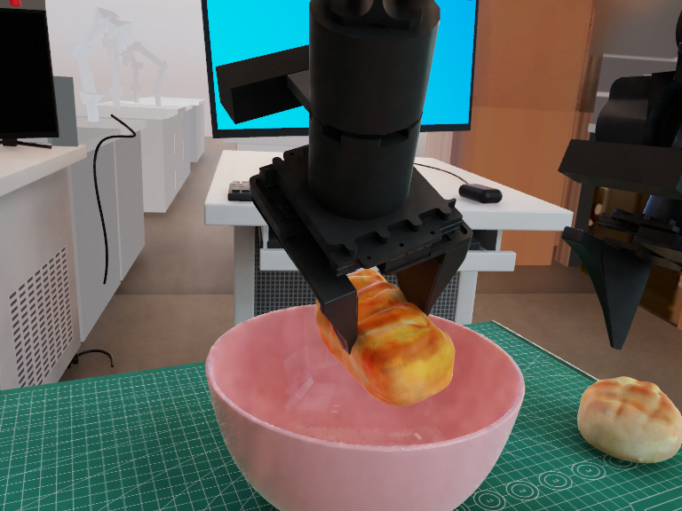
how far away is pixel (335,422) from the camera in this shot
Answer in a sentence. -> The z-distance from the camera to pixel (335,422) is 45.1 centimeters.
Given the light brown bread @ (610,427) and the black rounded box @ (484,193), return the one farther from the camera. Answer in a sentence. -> When the light brown bread @ (610,427) and the black rounded box @ (484,193) are compared by camera distance, the farther is the black rounded box.
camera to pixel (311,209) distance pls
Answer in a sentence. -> The depth of pixel (311,209) is 31.4 centimeters.
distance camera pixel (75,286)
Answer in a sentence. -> The camera depth at pixel (75,286) is 205.6 centimeters.
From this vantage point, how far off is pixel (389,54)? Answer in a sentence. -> Pixel (389,54) appears at a camera distance of 23.8 centimeters.
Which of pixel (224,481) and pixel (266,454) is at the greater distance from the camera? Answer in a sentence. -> Looking at pixel (224,481) and pixel (266,454), the one further back is pixel (224,481).
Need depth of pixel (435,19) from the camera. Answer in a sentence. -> From where the picture was taken, pixel (435,19) is about 24.7 centimeters away.
